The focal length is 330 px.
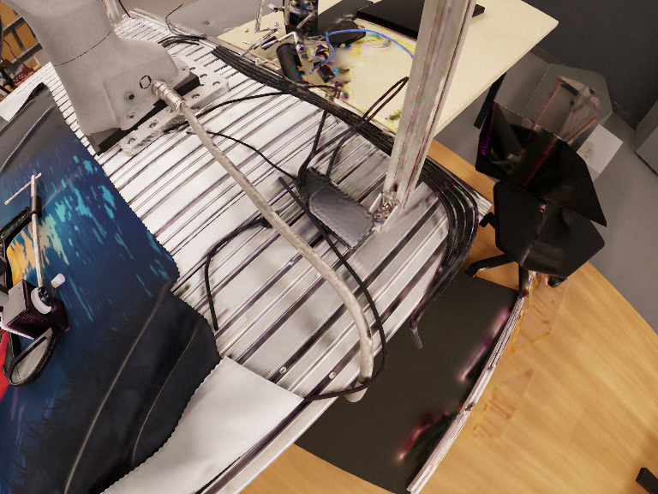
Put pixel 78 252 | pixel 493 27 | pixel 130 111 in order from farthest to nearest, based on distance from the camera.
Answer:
pixel 493 27 → pixel 130 111 → pixel 78 252

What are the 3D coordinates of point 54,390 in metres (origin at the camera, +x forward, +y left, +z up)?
(0.292, 0.351, -0.183)

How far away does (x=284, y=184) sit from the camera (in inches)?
16.33

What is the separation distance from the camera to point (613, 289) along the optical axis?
1.165 metres

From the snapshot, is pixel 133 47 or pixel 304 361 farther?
pixel 133 47

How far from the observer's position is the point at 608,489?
0.757 meters

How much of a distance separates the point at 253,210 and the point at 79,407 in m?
0.342

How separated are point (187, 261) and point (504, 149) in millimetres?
811

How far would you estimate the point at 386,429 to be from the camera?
0.757 metres

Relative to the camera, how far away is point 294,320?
0.354 metres

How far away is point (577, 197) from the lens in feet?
2.267

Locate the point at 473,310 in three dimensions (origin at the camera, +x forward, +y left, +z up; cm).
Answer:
(104.6, -49.3, -21.5)

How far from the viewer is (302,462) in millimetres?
890

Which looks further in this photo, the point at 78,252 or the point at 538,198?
the point at 538,198

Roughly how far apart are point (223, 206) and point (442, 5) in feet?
1.127

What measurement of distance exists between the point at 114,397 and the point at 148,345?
0.075 meters

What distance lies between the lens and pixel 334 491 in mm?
847
